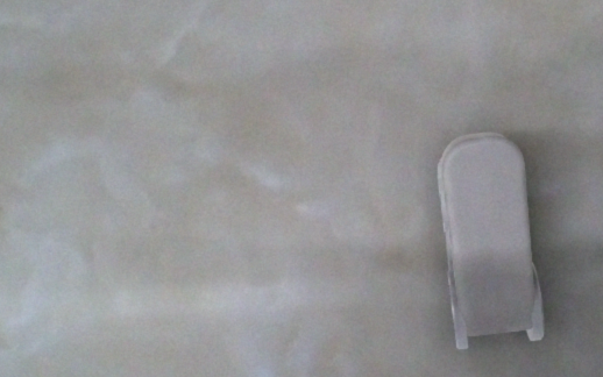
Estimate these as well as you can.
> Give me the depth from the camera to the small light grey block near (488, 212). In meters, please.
0.164
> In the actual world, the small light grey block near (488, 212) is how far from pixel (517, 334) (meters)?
0.058
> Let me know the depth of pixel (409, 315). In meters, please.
0.205
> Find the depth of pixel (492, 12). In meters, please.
0.203
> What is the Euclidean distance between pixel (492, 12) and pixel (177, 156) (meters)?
0.121
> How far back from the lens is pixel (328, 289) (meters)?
0.212
